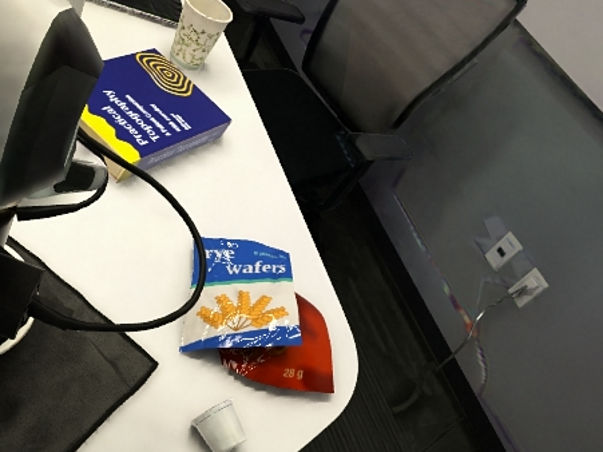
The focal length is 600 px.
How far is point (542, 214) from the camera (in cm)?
174.6
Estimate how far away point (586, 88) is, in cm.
161.8
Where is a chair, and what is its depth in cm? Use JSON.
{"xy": [369, 58], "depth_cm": 179.0}
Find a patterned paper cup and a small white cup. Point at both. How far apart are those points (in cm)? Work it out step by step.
Patterned paper cup: at (209, 14), depth ≈ 107.2 cm
Small white cup: at (223, 415), depth ≈ 61.0 cm
Gap in the image plane ≈ 60.5 cm
Depth gap = 107.2 - 61.0 = 46.2 cm
Total distance = √(gap in the image plane² + depth gap²) = √(60.5² + 46.2²) = 76.1 cm
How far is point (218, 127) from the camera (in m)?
0.94
